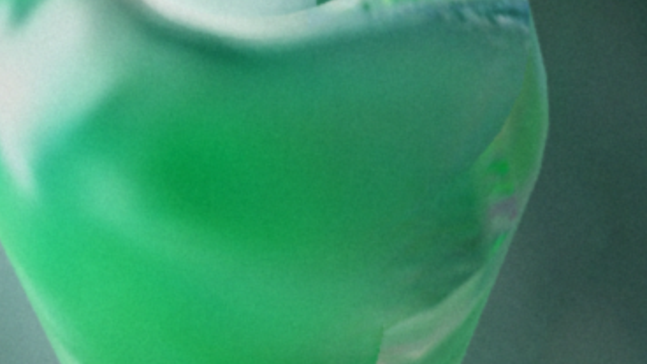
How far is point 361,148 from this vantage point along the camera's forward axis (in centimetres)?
10.2

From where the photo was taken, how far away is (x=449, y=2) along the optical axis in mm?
108

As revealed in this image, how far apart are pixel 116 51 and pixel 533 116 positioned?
4.6 centimetres

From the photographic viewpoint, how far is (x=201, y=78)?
0.099 metres

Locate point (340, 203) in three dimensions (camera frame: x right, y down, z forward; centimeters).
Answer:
(0.2, 0.2, 10.2)

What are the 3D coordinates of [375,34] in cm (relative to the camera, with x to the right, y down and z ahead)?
(0.5, -1.4, 10.2)

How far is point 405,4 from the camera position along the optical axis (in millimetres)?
105

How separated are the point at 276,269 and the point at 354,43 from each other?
2.3 cm

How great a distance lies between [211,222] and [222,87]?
0.042ft

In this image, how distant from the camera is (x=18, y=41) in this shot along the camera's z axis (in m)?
0.108

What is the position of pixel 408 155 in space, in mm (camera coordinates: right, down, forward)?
(8, -3, 104)

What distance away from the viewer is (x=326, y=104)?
101 millimetres

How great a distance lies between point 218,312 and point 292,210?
14mm

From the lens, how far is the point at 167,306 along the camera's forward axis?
0.107m

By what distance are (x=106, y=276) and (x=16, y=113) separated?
1.9cm

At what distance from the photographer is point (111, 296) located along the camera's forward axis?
10.9 cm

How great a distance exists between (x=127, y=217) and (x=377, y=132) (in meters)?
0.025

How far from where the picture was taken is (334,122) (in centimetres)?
10.1
